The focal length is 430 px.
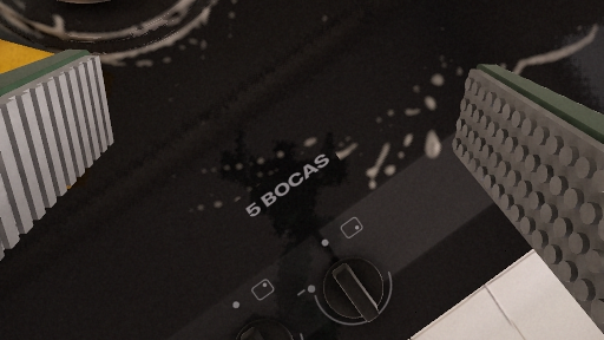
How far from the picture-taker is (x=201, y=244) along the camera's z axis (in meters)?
0.283

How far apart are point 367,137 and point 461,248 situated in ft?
0.325

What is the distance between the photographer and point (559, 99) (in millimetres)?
78

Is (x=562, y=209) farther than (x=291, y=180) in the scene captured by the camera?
No

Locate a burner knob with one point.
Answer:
[359,296]

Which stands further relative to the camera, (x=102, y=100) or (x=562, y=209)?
(x=102, y=100)

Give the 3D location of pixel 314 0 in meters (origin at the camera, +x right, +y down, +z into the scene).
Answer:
(0.008, -0.110, 0.278)

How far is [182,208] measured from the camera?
0.922 feet

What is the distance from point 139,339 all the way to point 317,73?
21.1 centimetres

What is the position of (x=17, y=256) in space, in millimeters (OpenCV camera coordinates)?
(-185, 56, 278)

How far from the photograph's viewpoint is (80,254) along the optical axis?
280 mm

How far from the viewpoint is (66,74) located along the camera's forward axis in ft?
0.282

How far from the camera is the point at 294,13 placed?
10.96 inches

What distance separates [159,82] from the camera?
0.277 meters

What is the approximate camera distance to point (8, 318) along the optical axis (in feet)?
0.918

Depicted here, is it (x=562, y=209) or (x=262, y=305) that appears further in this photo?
(x=262, y=305)

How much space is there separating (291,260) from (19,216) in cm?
22.4

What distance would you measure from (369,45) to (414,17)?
35 mm
